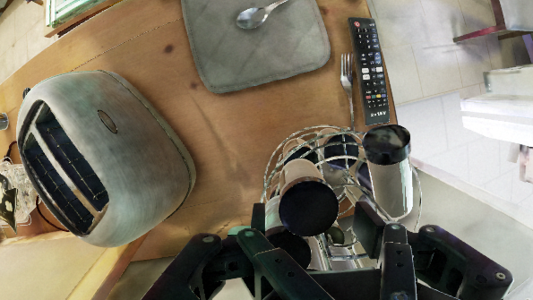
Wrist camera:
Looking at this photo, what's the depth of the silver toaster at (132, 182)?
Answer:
Its depth is about 25.8 centimeters.
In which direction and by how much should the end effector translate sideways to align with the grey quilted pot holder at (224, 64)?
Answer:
Just about 9.5 centimeters left.
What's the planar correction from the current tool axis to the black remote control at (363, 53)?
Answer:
Move the gripper 11.7 centimeters right and 14.7 centimeters up.
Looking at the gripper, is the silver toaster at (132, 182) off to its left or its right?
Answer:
Left, that's it.
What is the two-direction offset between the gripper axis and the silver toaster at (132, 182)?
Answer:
The alignment correction needed for the silver toaster at (132, 182) in the tool frame is 17.9 centimeters left and 1.2 centimeters down.
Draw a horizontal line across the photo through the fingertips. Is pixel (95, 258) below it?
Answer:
Yes.
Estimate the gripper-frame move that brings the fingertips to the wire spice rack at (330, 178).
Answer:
In the end effector's own frame, reaching the wire spice rack at (330, 178) takes a move of 7.5 centimeters right, 5.6 centimeters down and 24.6 centimeters forward.
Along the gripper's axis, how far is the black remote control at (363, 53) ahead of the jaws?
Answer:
22.9 centimeters in the pointing direction.
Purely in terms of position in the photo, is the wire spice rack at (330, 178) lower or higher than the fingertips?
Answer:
The wire spice rack at (330, 178) is higher in the photo.
